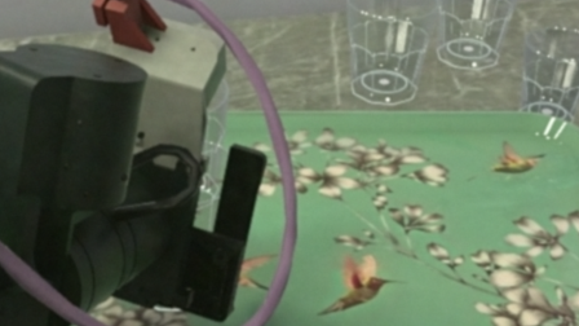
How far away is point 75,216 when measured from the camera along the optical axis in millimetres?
385

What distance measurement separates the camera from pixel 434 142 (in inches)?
31.04

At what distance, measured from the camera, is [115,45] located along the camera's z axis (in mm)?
470

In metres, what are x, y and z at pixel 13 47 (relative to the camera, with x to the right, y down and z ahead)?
(-0.281, -0.117, 0.930)

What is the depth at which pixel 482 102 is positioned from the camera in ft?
2.817

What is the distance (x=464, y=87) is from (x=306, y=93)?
0.154 m

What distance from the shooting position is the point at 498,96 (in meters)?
0.870

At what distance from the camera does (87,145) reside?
1.237 ft

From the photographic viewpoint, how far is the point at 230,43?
0.424 meters

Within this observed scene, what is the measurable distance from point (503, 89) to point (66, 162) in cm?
59.0

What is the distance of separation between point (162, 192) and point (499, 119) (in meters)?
0.409

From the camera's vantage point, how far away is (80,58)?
39.8 centimetres

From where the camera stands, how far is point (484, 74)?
0.906 meters

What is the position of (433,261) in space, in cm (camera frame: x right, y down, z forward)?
(10.4, 7.2, 65.3)

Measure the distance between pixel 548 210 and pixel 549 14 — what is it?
1.268 ft

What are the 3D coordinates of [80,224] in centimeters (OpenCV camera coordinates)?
(-9.5, 2.8, 41.0)
